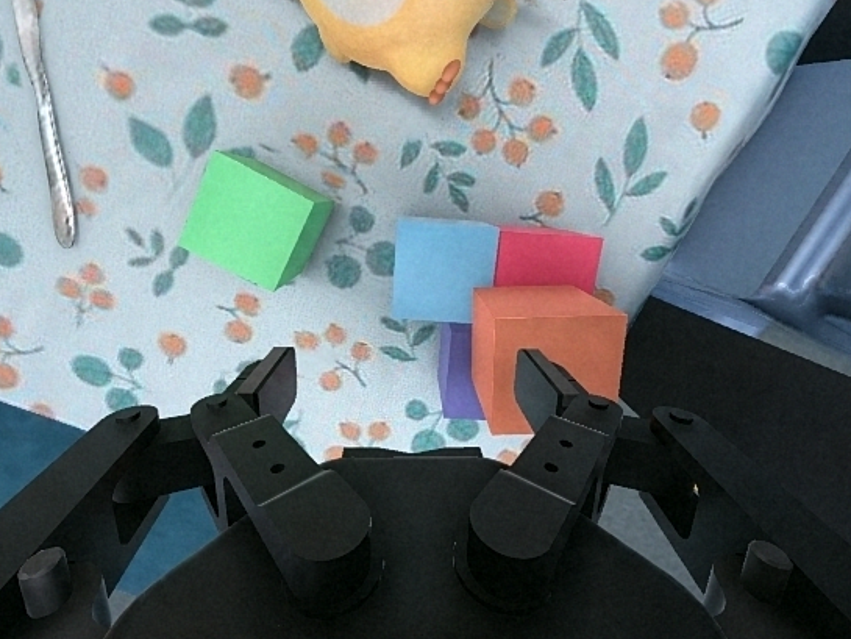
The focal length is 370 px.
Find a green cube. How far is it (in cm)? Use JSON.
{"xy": [253, 200], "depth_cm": 24.5}
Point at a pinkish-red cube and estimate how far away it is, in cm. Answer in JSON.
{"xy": [567, 263], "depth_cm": 25.7}
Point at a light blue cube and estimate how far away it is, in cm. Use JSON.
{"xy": [458, 249], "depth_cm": 25.5}
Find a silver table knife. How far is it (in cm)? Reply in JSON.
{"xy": [24, 14], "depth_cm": 27.9}
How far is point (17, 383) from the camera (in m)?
0.354
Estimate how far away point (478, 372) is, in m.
0.247
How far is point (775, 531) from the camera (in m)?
0.062
